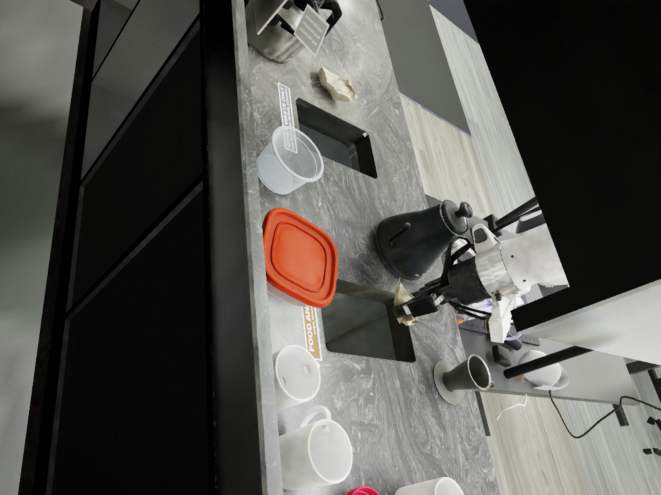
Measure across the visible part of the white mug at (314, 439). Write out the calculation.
True span ≈ 11.1 cm
Edge pixels: (312, 407), (318, 485)
Span in the image = √((318 − 312)² + (485 − 407)²) = 78 px
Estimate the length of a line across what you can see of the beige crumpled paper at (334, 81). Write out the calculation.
True span ≈ 10.9 cm
Edge pixels: (322, 66), (350, 101)
Span in the image = √((350 − 322)² + (101 − 66)²) = 45 px
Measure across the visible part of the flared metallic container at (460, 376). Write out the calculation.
True span ≈ 11.1 cm
Edge pixels: (436, 388), (485, 364)
Span in the image = √((485 − 436)² + (388 − 364)²) = 55 px
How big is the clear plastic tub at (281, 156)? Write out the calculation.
True span ≈ 12.6 cm
Edge pixels: (265, 185), (311, 140)
Span in the image = √((311 − 265)² + (185 − 140)²) = 64 px
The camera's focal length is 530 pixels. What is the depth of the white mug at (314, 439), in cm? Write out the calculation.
Distance = focal length × true span / span in the image = 530 × 11.1 / 78 = 75.4 cm
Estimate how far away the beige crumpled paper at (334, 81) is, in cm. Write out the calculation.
Distance = focal length × true span / span in the image = 530 × 10.9 / 45 = 128.4 cm
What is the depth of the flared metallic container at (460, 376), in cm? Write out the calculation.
Distance = focal length × true span / span in the image = 530 × 11.1 / 55 = 107.0 cm
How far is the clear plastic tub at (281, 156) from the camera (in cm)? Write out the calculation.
Distance = focal length × true span / span in the image = 530 × 12.6 / 64 = 104.3 cm
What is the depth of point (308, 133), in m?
1.482
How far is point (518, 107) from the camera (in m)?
0.452
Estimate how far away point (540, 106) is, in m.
0.436
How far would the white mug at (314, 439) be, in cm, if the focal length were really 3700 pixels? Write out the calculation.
Distance = focal length × true span / span in the image = 3700 × 11.1 / 78 = 526.5 cm
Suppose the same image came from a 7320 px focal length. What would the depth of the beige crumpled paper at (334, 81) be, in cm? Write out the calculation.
Distance = focal length × true span / span in the image = 7320 × 10.9 / 45 = 1773.1 cm
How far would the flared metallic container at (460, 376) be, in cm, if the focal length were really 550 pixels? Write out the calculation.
Distance = focal length × true span / span in the image = 550 × 11.1 / 55 = 111.0 cm
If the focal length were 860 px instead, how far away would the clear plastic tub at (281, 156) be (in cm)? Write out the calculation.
Distance = focal length × true span / span in the image = 860 × 12.6 / 64 = 169.3 cm
